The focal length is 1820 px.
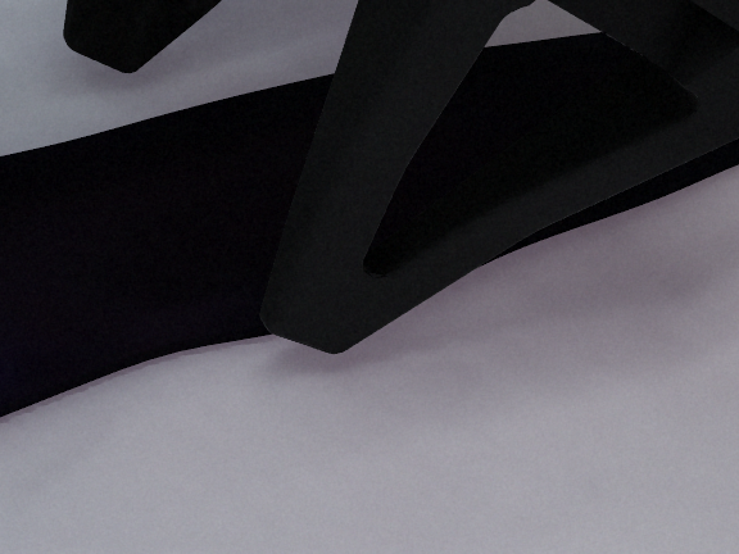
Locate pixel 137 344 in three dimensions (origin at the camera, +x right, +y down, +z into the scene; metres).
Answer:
(-0.032, 0.009, 0.255)

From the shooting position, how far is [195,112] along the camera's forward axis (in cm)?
30.7

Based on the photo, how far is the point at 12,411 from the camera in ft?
0.800

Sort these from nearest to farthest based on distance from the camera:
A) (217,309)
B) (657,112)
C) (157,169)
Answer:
1. (657,112)
2. (217,309)
3. (157,169)

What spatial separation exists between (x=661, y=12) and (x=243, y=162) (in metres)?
0.086

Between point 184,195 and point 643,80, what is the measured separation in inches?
3.05

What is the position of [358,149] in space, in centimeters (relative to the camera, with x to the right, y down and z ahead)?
(-0.1, -1.6, 22.8)

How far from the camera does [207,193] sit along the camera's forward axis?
11.22 inches

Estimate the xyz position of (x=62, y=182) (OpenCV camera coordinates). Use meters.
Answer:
(-0.048, -0.015, 0.285)

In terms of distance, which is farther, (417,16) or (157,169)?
(157,169)

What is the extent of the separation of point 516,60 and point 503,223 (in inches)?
3.43

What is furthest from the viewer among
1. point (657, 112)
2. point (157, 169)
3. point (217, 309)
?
point (157, 169)

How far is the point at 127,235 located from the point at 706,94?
9.1cm

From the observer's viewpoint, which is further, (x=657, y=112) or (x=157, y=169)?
(x=157, y=169)

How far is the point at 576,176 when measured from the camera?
0.243 m

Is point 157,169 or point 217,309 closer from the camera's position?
point 217,309

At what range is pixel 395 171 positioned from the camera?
0.233 meters

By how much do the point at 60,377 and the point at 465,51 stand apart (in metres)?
0.073

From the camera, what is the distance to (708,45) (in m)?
0.231

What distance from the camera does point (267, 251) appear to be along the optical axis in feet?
0.899

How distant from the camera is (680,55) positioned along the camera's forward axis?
23.3 cm

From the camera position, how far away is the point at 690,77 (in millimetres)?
232

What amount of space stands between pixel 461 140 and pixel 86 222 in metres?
0.066
